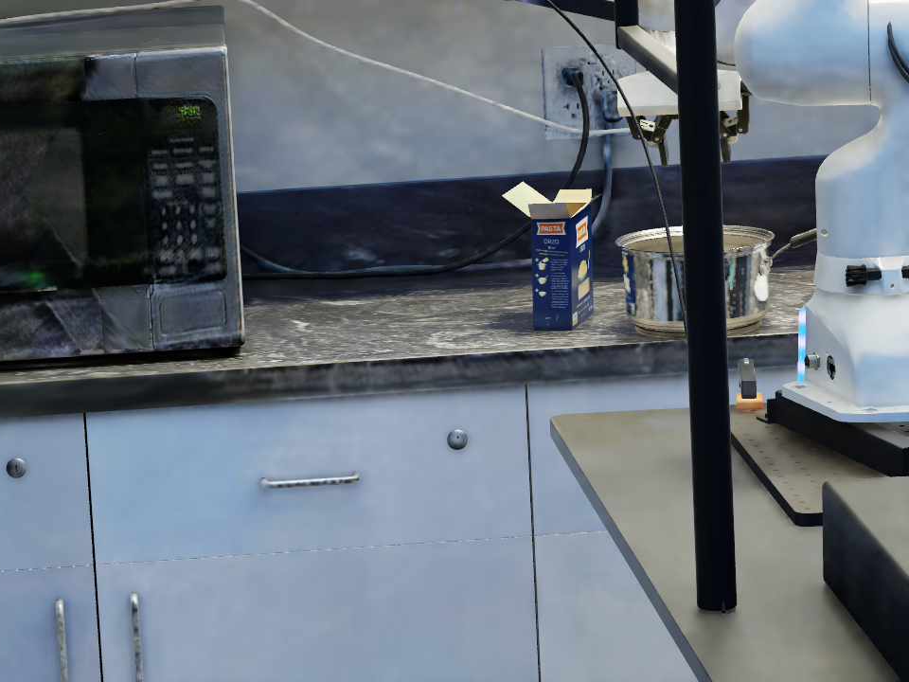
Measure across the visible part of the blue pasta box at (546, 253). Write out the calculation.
True span ≈ 15.0 cm
Endpoints: (541, 330), (551, 201)
Span in the image = sqrt((551 - 541)^2 + (330 - 201)^2) = 129 px
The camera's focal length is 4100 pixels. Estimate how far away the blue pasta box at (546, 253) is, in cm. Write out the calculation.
Depth = focal length * true span / span in the image = 4100 * 15.0 / 129 = 476.7 cm
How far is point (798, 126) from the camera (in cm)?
507.0
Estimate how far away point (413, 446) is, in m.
4.50
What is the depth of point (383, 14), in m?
5.02
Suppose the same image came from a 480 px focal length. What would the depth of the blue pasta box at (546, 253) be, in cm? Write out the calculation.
Depth = focal length * true span / span in the image = 480 * 15.0 / 129 = 55.8 cm
